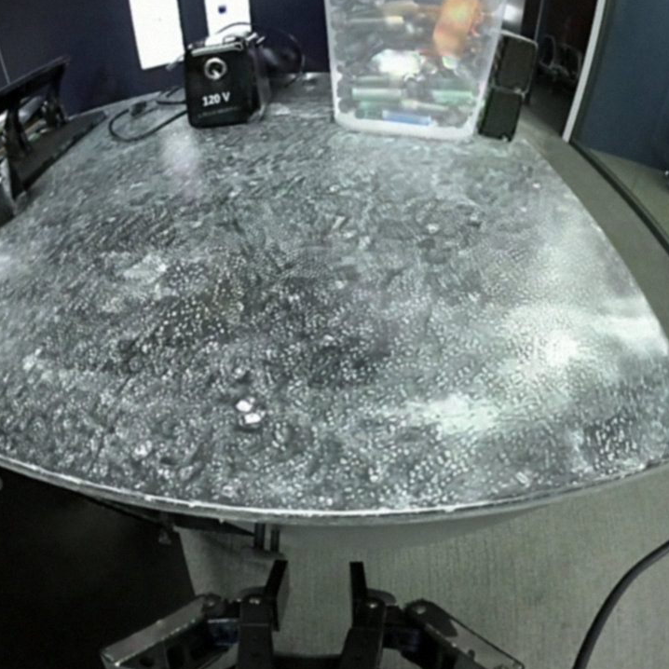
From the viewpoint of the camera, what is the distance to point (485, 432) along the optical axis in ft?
0.455

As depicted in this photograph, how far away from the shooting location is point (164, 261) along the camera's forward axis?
0.204 m

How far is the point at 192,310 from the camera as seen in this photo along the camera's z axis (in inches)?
7.09

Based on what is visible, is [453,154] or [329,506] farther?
[453,154]

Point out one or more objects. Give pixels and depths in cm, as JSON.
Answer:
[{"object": "black hole punch", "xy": [24, 161], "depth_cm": 33.6}, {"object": "black electric pencil sharpener", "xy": [213, 64], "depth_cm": 28.0}]

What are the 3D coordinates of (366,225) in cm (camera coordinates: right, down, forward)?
(2.0, -6.9, 22.1)

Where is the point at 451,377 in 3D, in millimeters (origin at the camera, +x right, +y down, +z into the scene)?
(52, 20, 155)

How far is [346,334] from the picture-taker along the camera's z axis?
0.558 feet

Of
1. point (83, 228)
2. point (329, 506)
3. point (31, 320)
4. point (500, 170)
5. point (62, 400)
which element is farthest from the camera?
point (500, 170)

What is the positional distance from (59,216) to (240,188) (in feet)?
0.599

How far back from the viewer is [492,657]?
0.075 m

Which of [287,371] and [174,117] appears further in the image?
[174,117]

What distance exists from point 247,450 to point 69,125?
62.2 cm

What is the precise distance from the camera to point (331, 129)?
0.320 meters

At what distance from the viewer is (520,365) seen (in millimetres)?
158

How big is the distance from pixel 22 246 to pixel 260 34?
350 millimetres

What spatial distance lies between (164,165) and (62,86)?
0.513 metres

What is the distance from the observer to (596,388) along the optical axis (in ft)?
0.485
